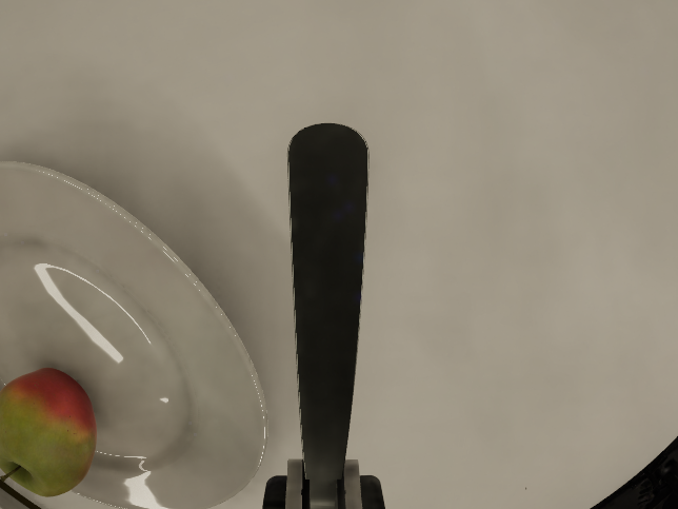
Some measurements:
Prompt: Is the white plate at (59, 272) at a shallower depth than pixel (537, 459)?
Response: Yes

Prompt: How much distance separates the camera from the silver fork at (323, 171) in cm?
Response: 6.9 centimeters

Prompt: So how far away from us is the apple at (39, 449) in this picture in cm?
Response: 10.8 centimeters

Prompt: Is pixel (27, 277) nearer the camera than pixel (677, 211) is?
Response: Yes

